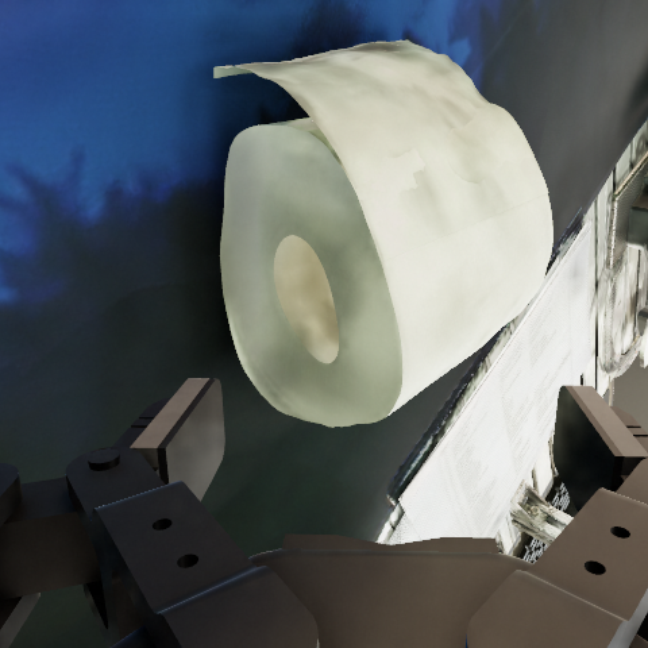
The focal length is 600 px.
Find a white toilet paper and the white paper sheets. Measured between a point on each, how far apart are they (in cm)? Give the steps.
White toilet paper: at (438, 251), depth ≈ 20.2 cm
White paper sheets: at (489, 424), depth ≈ 50.3 cm
Gap across the image ≈ 12.8 cm
Depth gap = 50.3 − 20.2 = 30.1 cm
Total distance = √(gap across the image² + depth gap²) = √(12.8² + 30.1²) = 32.7 cm
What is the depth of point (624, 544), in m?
0.08
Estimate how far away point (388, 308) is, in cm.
18.8
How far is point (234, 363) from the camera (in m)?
0.26
